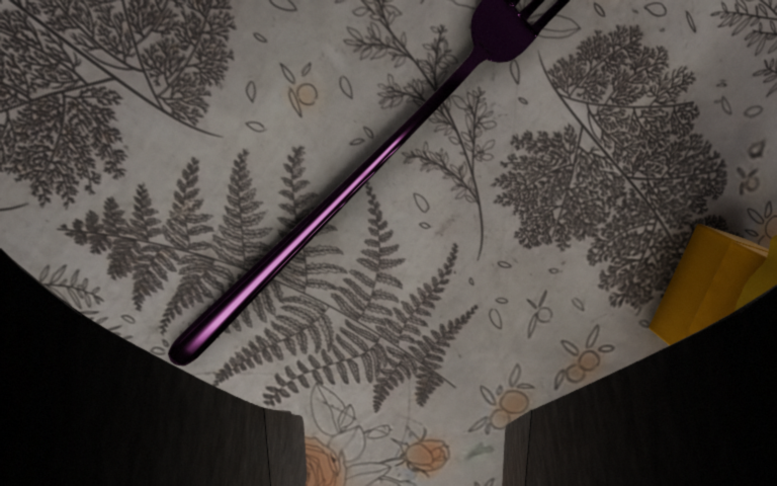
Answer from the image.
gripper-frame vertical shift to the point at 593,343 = Down: 0.096 m
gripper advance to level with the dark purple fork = 0.176 m
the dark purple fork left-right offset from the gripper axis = Right: 0.037 m
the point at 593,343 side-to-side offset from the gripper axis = Right: 0.088 m
